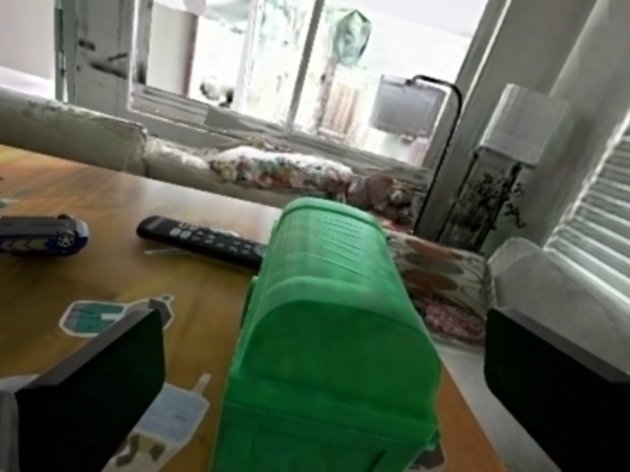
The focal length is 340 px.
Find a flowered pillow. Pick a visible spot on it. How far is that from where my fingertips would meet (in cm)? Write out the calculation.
Where the fingertips would meet: pixel (322, 326), depth ≈ 10.1 cm
Flowered pillow: pixel (301, 176), depth ≈ 140.2 cm
Forward = object depth - fingertip depth = 140.2 - 10.1 = 130.1 cm
Right of the fingertips ≈ -4.8 cm
Down from the fingertips ≈ -22.4 cm
Total distance = √(forward² + right² + down²) = √(130.1² + (-4.8)² + (-22.4)²) = 132.1 cm
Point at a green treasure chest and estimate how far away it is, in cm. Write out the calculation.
Pixel: (318, 306)
Edge pixels: (237, 343), (439, 382)
Size in pixels = √((439 - 237)² + (382 - 343)²) = 206 px
Physical size ≈ 7.4 cm
Distance from the camera = focal length · physical size / size in pixels = 340 · 7.4 / 206 = 12.2 cm
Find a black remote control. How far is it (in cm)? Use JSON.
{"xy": [229, 245], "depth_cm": 29.8}
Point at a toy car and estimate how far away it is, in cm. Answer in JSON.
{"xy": [24, 241], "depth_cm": 22.1}
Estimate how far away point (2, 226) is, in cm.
22.3
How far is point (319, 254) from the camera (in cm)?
14.9
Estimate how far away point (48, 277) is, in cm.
22.4
